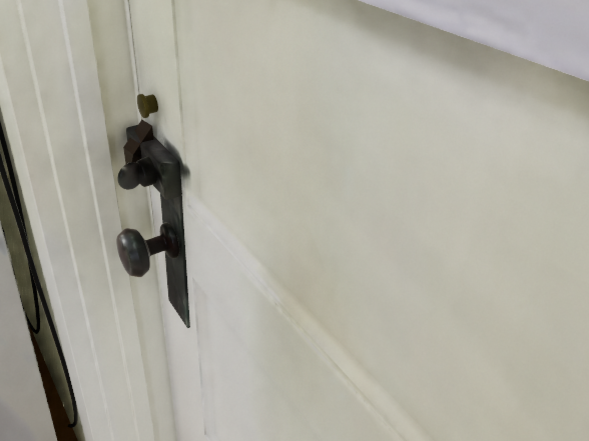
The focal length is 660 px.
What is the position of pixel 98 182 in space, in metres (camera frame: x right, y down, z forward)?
(-0.217, -0.042, 0.711)

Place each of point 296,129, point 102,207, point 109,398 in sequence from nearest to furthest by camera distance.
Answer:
point 296,129, point 102,207, point 109,398

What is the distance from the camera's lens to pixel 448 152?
13.16 inches

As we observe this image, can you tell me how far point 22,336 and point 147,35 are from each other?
598mm

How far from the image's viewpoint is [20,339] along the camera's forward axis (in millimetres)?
999

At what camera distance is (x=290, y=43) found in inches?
16.80

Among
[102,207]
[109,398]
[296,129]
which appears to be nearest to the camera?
[296,129]

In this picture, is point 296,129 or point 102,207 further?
point 102,207

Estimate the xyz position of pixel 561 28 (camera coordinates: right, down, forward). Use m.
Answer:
(0.086, -0.062, 0.224)

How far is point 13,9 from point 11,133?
6.02 inches

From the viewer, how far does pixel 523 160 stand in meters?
0.297

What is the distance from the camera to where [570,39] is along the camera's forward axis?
0.222 metres

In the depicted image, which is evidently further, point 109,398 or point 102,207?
point 109,398

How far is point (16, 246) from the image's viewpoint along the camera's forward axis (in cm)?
135.2

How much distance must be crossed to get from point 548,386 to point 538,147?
11.6 centimetres

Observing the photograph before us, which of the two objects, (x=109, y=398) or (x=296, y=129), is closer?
(x=296, y=129)

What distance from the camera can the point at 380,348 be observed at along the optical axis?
442 millimetres

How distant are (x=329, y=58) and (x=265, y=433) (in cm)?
43.6

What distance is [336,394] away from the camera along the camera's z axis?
499 mm

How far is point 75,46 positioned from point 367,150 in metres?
0.367

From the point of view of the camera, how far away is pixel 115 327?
0.838m

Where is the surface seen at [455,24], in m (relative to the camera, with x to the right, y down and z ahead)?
(0.061, -0.075, 0.261)

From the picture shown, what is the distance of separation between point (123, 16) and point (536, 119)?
47.9cm
